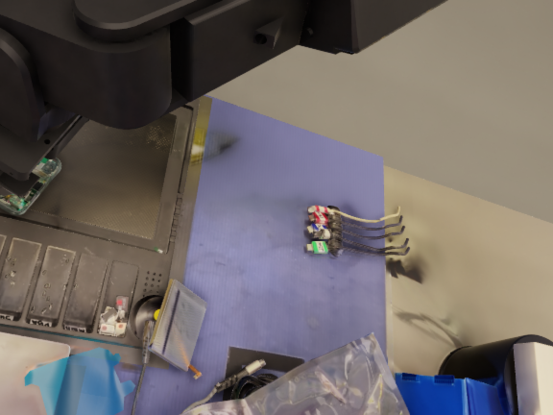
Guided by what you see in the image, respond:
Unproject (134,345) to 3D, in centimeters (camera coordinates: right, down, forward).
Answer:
(-12.8, 12.5, 47.2)

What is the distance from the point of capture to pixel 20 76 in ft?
0.95

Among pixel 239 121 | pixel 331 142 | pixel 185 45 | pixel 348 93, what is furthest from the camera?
pixel 348 93

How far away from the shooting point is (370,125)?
1.83m

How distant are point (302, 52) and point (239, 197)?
4.391 feet

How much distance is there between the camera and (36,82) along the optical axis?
30.0 cm

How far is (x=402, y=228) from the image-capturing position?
2.304 ft

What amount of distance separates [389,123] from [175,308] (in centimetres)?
152.8

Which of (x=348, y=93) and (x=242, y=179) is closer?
(x=242, y=179)

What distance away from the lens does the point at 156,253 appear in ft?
1.69

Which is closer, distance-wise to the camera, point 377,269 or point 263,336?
point 263,336

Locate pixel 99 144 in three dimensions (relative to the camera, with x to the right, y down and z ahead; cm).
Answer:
(-18.3, -6.5, 53.8)

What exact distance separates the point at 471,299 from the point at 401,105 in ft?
4.39

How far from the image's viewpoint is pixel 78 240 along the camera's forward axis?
1.594 feet

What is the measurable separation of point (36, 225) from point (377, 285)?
1.263 feet

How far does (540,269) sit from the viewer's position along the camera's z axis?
0.81 meters

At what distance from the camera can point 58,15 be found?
27.6 centimetres
